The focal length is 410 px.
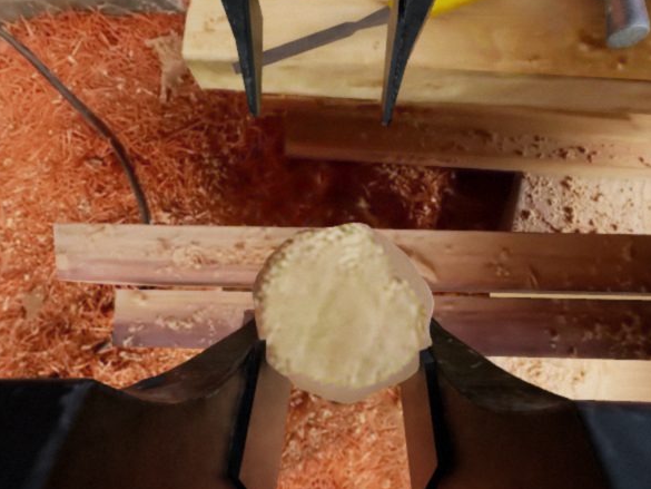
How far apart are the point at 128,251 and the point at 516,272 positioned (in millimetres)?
304

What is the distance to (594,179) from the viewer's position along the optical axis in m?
0.503

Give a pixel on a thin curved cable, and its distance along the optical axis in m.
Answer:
(134, 178), 0.565 m

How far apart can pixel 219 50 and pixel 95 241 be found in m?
0.180

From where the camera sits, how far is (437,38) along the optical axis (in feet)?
1.086

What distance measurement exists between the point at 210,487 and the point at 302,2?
35.9 cm

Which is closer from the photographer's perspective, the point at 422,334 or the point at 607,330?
the point at 422,334

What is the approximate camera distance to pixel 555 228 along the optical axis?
49.1 centimetres

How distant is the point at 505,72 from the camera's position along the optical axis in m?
0.327

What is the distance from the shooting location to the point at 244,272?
322 millimetres

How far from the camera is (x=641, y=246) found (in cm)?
32.4

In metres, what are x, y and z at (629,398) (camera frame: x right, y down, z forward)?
(0.337, 0.171, 0.454)

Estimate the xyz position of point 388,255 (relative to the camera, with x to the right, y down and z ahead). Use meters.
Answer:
(0.015, 0.003, 0.099)

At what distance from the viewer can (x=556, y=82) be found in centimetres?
33.6

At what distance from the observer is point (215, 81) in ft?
1.214

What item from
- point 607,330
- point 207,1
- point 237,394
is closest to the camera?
point 237,394

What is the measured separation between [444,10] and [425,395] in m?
0.332

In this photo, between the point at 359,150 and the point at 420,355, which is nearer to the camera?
the point at 420,355
